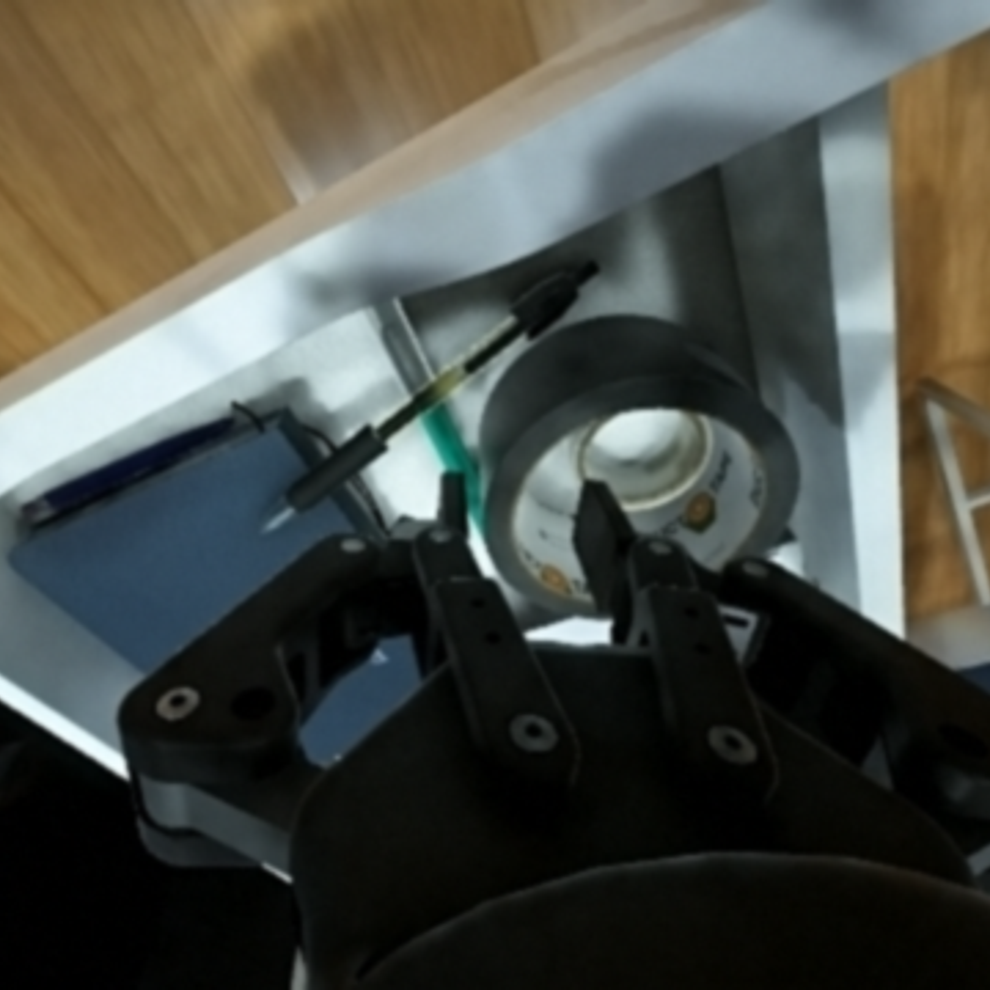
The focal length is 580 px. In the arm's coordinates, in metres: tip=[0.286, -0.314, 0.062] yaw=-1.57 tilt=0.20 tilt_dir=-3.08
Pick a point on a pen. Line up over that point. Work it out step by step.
Pen: at (537, 309)
Spot straight below the gripper: (515, 485)
Error right in the image ≈ 0.003 m
Error up in the image ≈ 0.044 m
Image right, in the arm's axes = (cos(yaw), sin(yaw)) = (cos(-1.57), sin(-1.57)) = (0.001, -1.000)
Image up, in the arm's axes = (-sin(yaw), cos(yaw)) = (1.000, 0.001)
Move = error right × image right + error up × image up = 0.003 × (0.001, -1.000) + 0.044 × (1.000, 0.001) = (0.044, -0.003) m
New position = tip + move = (0.286, -0.314) + (0.044, -0.003) = (0.330, -0.317) m
Length of the move = √(0.044² + (-0.003)²) = 0.044 m
Already lined up (within 0.02 m)? 0.044 ≥ 0.02, so no
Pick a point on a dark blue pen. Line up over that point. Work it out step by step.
Dark blue pen: at (136, 463)
Spot straight below the gripper: (515, 485)
Error right in the image ≈ -0.138 m
Error up in the image ≈ -0.029 m (measured parallel to the ground, though from here the point appears above the landing spot)
Image right, in the arm's axes = (cos(yaw), sin(yaw)) = (cos(-1.57), sin(-1.57)) = (0.001, -1.000)
Image up, in the arm's axes = (-sin(yaw), cos(yaw)) = (1.000, 0.001)
Move = error right × image right + error up × image up = -0.138 × (0.001, -1.000) + (-0.029) × (1.000, 0.001) = (-0.029, 0.138) m
New position = tip + move = (0.286, -0.314) + (-0.029, 0.138) = (0.257, -0.176) m
Length of the move = √((-0.029)² + 0.138²) = 0.141 m
Already lined up (within 0.02 m)? 0.141 ≥ 0.02, so no
